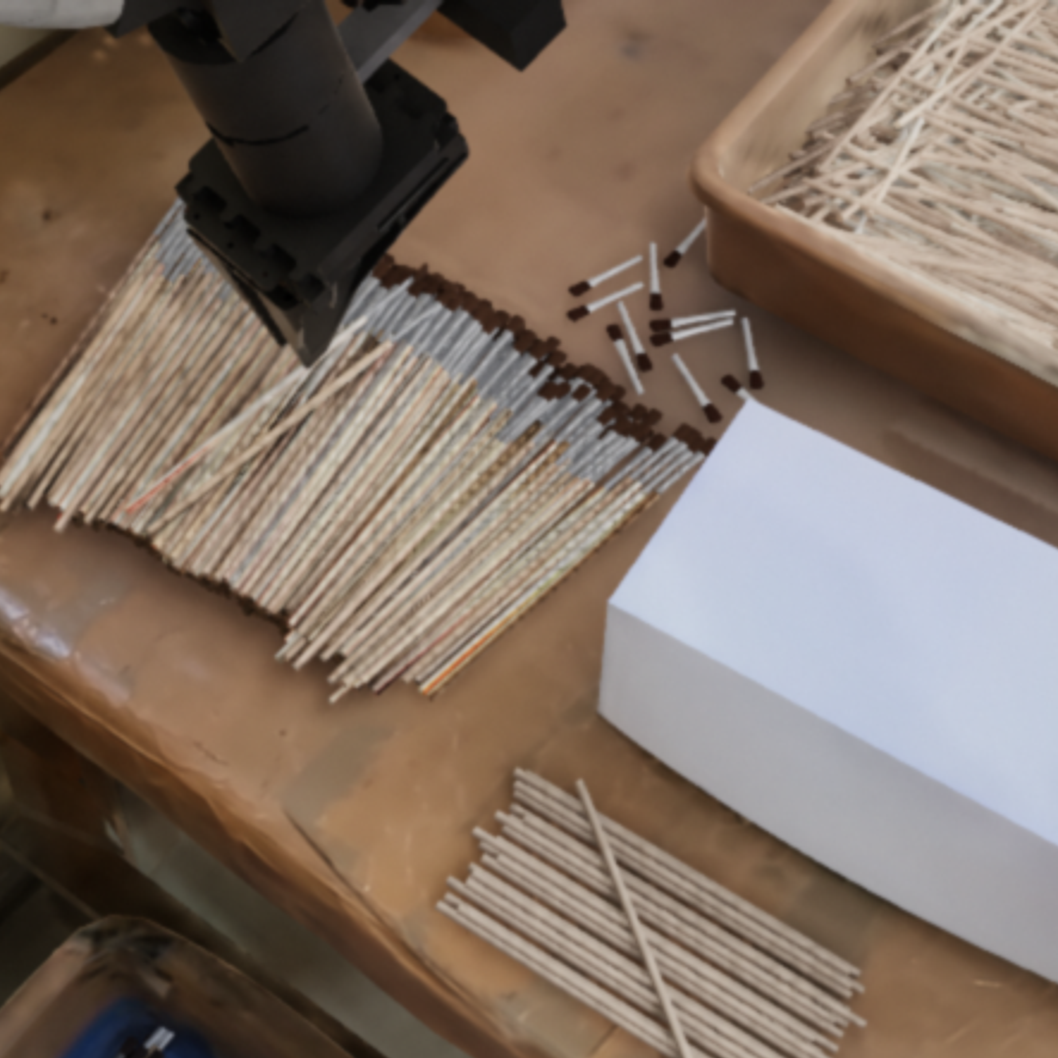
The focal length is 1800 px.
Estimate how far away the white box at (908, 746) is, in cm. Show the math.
True span ≈ 14.6 cm
Opposite edges: (844, 876), (1017, 530)
Span in pixels = √((1017 - 844)² + (876 - 530)²) = 387 px
Depth = focal length · true span / span in pixels = 1800 · 14.6 / 387 = 67.9 cm
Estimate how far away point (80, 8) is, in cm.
51.1
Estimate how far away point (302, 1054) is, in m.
0.844
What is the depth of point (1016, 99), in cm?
89.6
